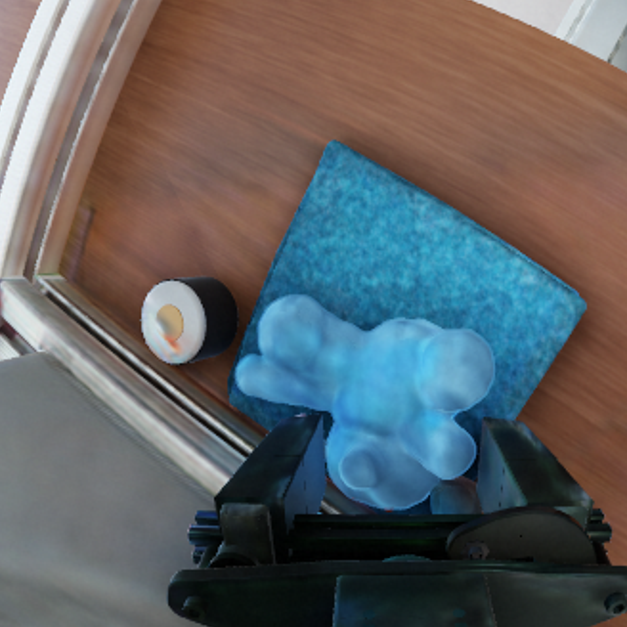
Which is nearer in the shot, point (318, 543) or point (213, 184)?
point (318, 543)

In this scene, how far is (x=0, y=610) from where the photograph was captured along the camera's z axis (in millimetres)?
130

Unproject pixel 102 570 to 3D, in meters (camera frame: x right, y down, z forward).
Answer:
(-0.059, 0.068, 0.142)

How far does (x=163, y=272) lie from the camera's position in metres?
0.244

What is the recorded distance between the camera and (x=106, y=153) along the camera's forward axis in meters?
0.255

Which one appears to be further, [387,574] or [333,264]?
[333,264]

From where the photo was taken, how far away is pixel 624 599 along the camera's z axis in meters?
0.096

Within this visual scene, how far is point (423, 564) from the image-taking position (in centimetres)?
10.3

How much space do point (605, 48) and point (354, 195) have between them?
10.5cm

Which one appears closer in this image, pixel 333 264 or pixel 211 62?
pixel 333 264

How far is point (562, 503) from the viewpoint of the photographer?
111mm

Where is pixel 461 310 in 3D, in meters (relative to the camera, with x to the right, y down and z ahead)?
(0.047, -0.001, 0.182)

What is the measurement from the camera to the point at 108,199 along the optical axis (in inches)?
10.07

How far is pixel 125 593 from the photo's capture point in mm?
140

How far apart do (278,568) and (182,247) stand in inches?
6.27

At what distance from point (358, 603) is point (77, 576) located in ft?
0.283

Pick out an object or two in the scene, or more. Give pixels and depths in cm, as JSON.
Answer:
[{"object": "blue plush toy", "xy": [410, 396], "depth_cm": 16.5}]

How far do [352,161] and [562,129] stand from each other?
0.230 ft
